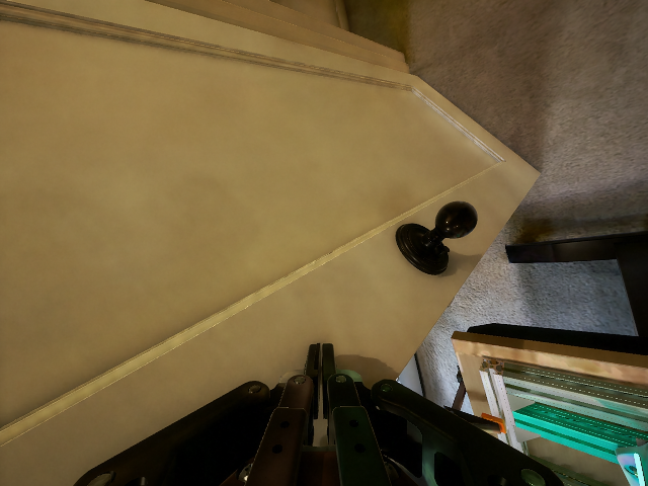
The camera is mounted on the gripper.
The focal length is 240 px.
Looking at this photo, is pixel 435,257 or pixel 626,340 farther from where the picture was taken?
Pixel 626,340
What distance separates pixel 95,35 from pixel 459,447? (in millimeters)
488 mm
Pixel 459,447 — depth? (in millimeters)
73 mm
pixel 344,116 vs pixel 563,65, which is further away
Pixel 563,65
Guess how far pixel 594,358 is from the lens. (in millimeters)
363 mm
